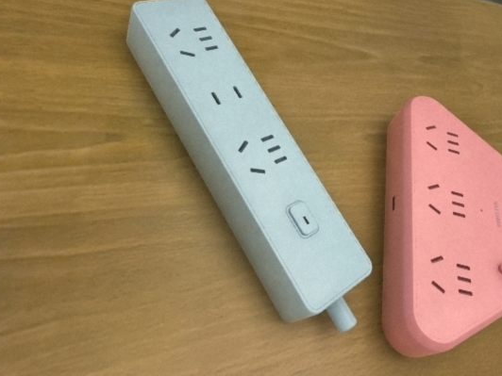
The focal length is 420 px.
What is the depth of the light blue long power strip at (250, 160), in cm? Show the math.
Physical size ≈ 4.9 cm
Edge pixels: (206, 186), (292, 137)
Size in pixels = √((292 - 206)² + (186 - 137)²) = 99 px
Distance = focal length · physical size / size in pixels = 420 · 4.9 / 99 = 20.8 cm
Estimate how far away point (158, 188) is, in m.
0.201
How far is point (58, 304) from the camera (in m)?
0.162
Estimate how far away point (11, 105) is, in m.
0.190
